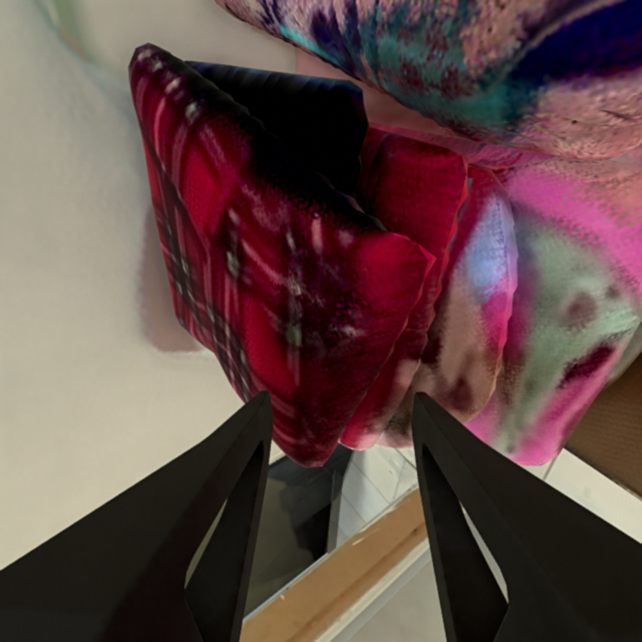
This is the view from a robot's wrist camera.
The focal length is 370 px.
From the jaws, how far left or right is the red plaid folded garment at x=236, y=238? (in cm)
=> left: 3.5
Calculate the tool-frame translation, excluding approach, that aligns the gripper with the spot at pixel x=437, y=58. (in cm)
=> right: 2.1 / up: 9.1
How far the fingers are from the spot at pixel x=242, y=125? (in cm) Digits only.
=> 9.0
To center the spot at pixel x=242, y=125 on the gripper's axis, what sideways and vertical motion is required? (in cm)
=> left: 3.1 / up: 7.6
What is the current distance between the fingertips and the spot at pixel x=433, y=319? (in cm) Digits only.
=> 4.8
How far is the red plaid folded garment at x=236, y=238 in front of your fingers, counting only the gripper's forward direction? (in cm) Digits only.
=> 2.8
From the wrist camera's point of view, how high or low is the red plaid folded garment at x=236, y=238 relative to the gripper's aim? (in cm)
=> up: 4.4
